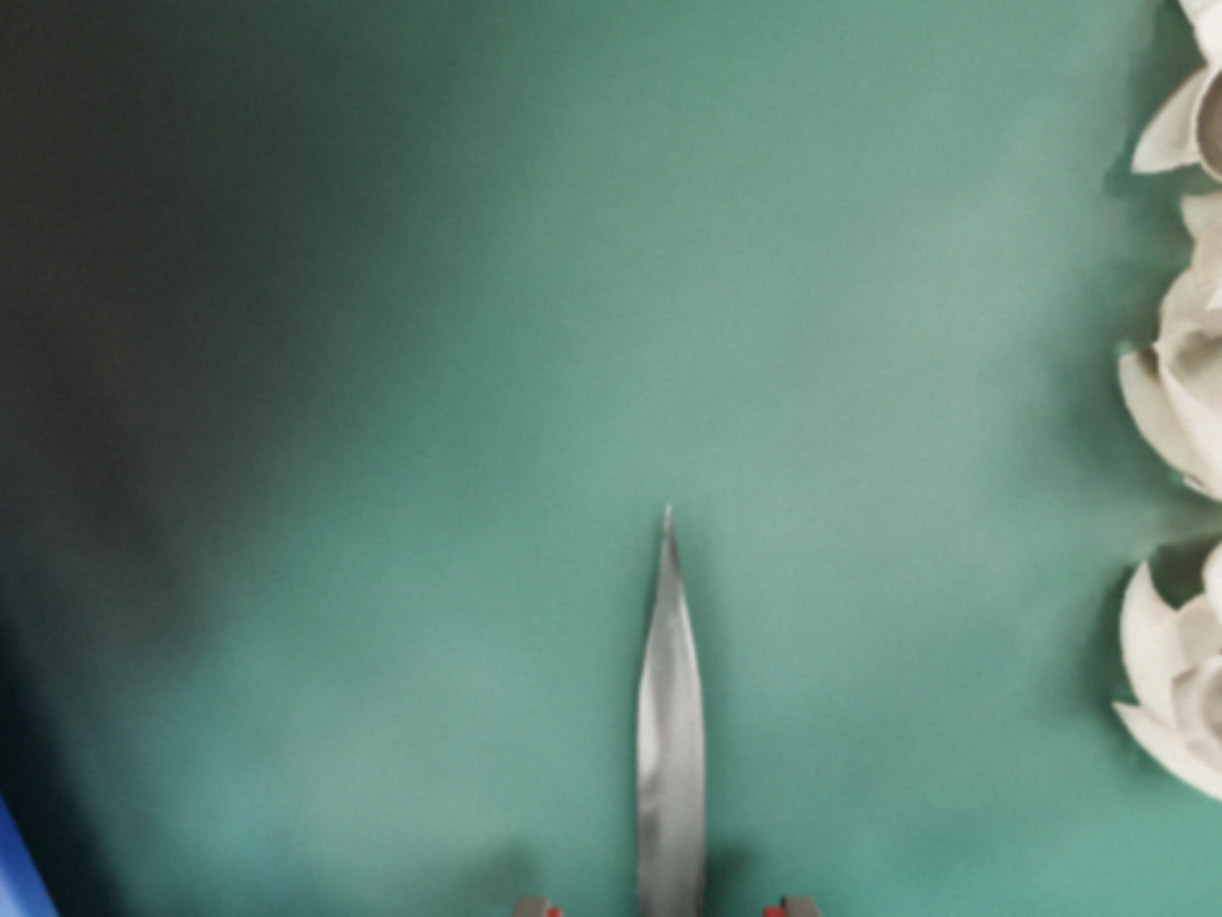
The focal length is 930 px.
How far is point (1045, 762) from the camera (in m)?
0.171
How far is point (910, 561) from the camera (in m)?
0.170
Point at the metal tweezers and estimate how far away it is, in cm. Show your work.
Location: (660, 849)
Opposite edges: (637, 857), (702, 857)
Span in pixels = 702 - 637 = 65 px
Physical span ≈ 1.2 cm
Depth = focal length * physical span / span in pixels = 930 * 1.2 / 65 = 17.2 cm
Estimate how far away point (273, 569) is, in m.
0.170
